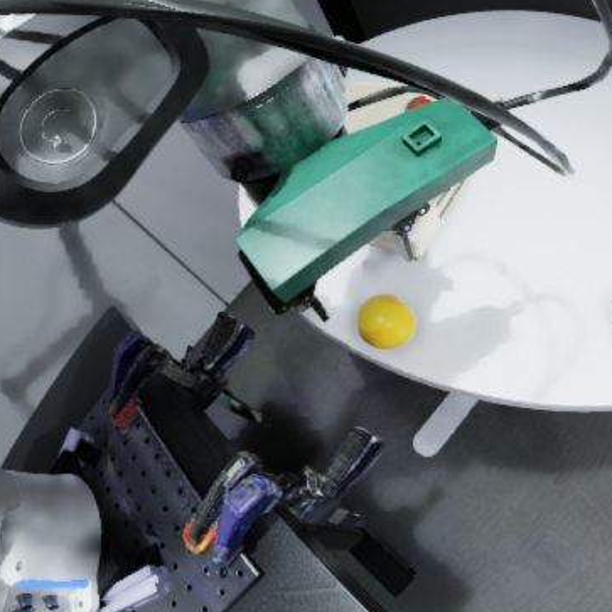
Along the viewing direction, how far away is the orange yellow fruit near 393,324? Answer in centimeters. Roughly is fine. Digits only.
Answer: 39
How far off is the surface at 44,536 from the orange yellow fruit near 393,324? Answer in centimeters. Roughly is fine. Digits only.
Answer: 38
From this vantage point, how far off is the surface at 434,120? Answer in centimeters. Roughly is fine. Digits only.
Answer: 18
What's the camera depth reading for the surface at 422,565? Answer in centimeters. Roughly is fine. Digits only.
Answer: 88
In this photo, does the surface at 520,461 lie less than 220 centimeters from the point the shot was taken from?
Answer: Yes
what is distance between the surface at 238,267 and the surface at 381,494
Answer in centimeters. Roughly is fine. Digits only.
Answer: 99
